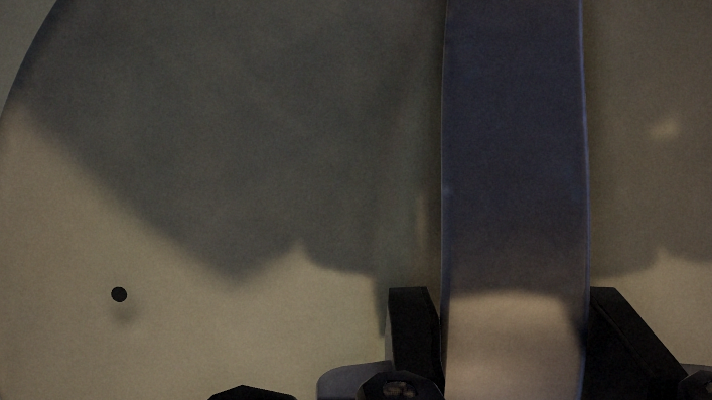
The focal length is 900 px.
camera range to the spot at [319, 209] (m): 0.17
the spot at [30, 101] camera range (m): 0.17
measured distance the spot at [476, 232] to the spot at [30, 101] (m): 0.09
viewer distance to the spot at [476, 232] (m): 0.15
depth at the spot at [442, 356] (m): 0.15
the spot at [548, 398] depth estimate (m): 0.15
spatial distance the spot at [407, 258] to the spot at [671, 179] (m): 0.05
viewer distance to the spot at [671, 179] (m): 0.17
